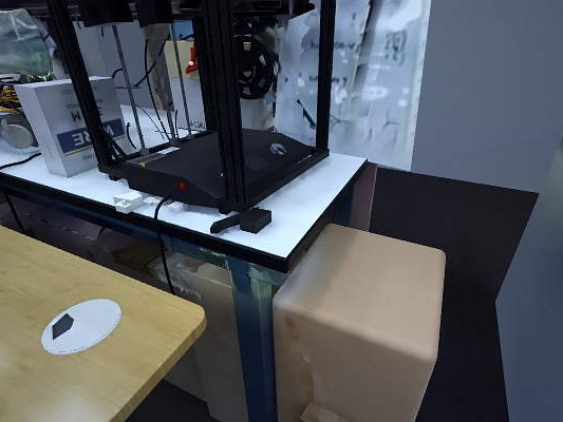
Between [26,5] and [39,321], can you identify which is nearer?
[39,321]

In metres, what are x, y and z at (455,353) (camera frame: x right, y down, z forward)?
(0.718, 0.588, 1.236)

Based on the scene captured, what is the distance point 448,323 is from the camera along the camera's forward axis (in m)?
1.371

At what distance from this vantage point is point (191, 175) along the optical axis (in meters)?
0.611

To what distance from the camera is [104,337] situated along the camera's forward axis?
1.401 feet

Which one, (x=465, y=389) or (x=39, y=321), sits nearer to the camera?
(x=39, y=321)

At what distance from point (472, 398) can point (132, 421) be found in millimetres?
1188

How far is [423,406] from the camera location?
1.065m

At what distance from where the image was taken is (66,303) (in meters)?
0.485

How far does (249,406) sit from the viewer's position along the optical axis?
85.6cm

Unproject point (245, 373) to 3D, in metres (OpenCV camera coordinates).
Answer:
(-0.089, 0.409, 0.786)

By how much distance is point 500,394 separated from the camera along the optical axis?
1.089 m

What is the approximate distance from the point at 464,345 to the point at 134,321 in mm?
1342

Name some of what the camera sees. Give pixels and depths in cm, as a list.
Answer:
- black block (258, 217): 56.7 cm
- white disc (85, 328): 43.9 cm
- white prints (136, 200): 65.1 cm

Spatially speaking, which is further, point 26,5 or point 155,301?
point 26,5

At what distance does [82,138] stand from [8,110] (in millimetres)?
249

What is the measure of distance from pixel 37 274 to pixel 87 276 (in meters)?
0.085

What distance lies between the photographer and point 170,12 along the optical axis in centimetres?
77.6
